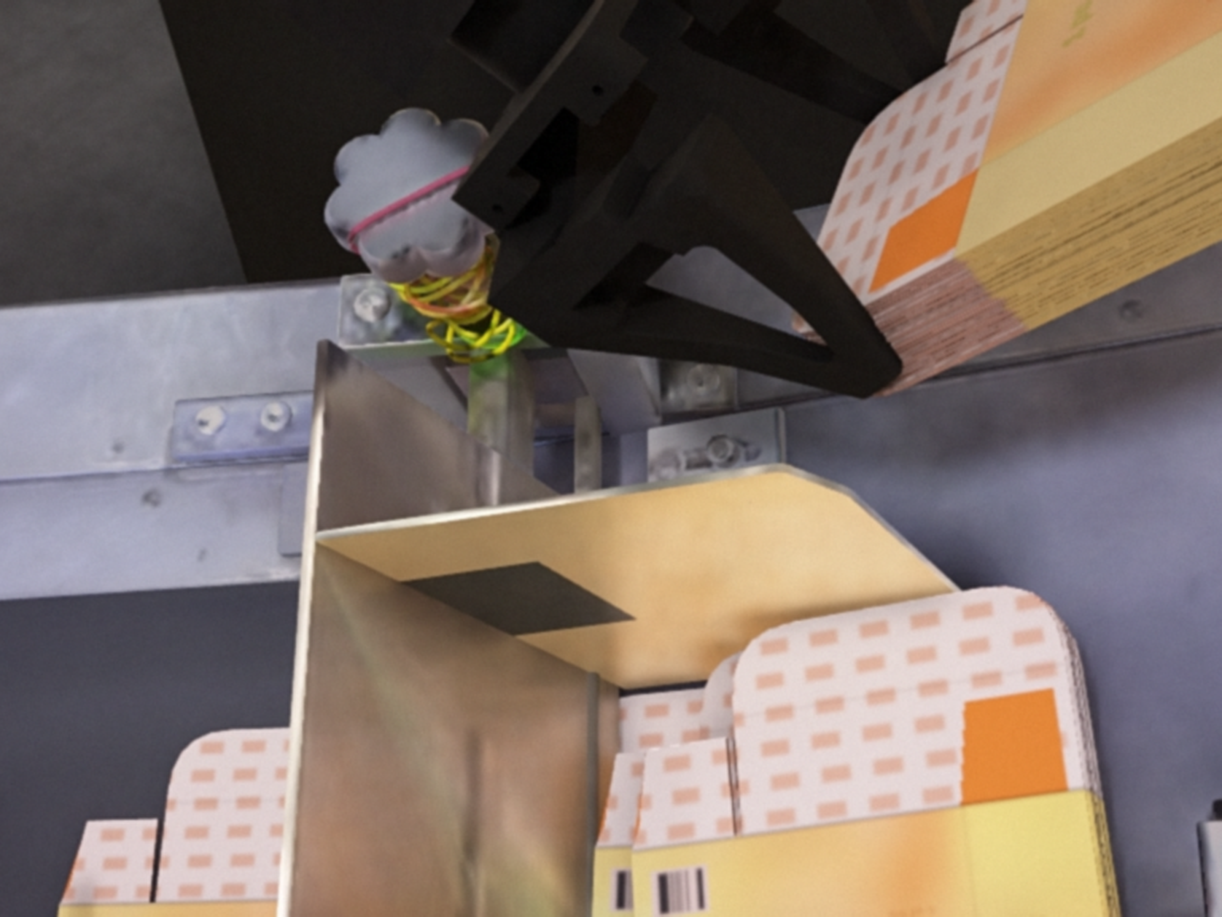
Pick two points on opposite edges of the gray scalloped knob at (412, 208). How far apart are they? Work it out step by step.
Real span: about 6.4 cm
Opposite edges: (394, 115), (438, 343)
Span in the image = sqrt((438 - 394)^2 + (343 - 115)^2) = 232 px
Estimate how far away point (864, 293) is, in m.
0.364
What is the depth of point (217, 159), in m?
1.213
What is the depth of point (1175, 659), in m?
0.465
